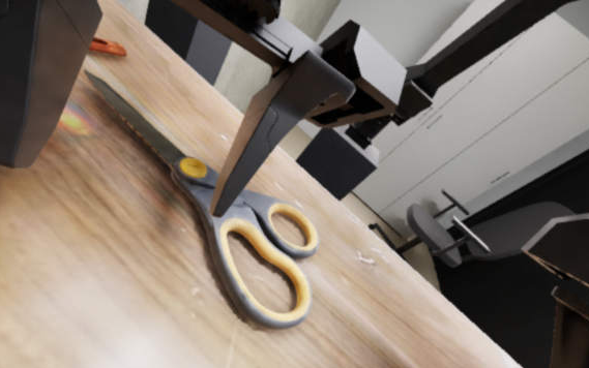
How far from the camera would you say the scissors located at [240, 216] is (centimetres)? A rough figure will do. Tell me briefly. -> 13 cm or so.
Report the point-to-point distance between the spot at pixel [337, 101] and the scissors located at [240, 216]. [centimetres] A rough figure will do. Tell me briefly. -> Estimated: 9 cm.
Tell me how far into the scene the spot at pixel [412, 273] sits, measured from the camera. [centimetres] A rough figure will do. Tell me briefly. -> It's 24 cm away.
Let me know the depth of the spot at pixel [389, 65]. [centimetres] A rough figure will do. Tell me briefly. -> Estimated at 10 cm.
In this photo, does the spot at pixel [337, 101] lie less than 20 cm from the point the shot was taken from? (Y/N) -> Y
